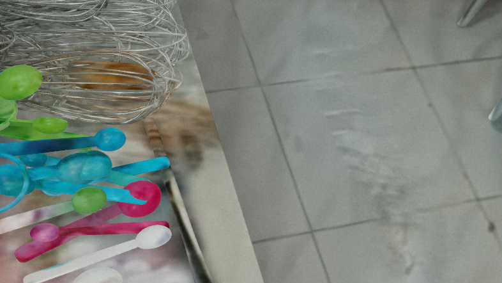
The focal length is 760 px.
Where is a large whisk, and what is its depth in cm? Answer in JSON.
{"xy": [82, 20], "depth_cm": 67.9}
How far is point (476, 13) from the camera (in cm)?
198.8
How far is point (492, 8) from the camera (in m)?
2.085
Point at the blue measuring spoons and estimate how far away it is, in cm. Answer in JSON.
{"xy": [91, 164], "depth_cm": 61.9}
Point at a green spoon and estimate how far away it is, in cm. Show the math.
Location: (25, 77)
Edges: (21, 64), (21, 99)
Apparent size = 99 - 64 = 35 px
Actual size: about 2.7 cm
Depth = focal length * actual size / apparent size = 760 * 2.7 / 35 = 58.6 cm
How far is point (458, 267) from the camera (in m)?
1.592
